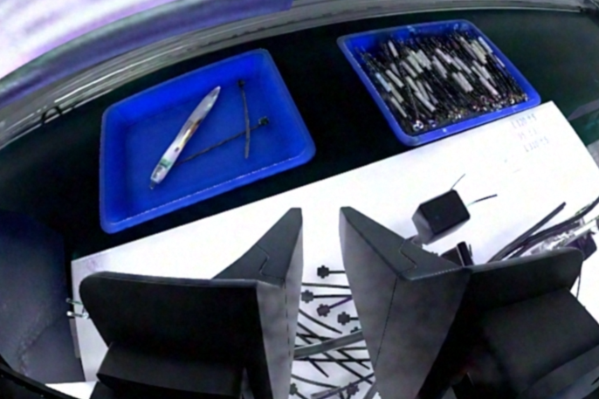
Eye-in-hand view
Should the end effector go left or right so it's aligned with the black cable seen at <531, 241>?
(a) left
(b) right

b

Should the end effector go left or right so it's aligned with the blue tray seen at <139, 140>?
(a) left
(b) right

a

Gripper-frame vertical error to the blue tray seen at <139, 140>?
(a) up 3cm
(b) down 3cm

b

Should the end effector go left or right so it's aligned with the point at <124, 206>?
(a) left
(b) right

a

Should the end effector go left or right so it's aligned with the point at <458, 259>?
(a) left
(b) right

b

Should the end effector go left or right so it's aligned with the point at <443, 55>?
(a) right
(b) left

a

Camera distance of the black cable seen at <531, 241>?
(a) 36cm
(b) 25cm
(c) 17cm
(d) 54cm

c

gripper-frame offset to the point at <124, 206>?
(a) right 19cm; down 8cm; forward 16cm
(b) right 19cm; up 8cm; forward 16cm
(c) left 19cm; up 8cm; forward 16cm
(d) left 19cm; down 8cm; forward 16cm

d

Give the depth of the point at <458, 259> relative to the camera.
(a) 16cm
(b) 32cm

a

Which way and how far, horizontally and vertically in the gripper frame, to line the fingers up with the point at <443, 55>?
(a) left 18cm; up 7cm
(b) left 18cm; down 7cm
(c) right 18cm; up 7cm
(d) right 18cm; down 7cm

c

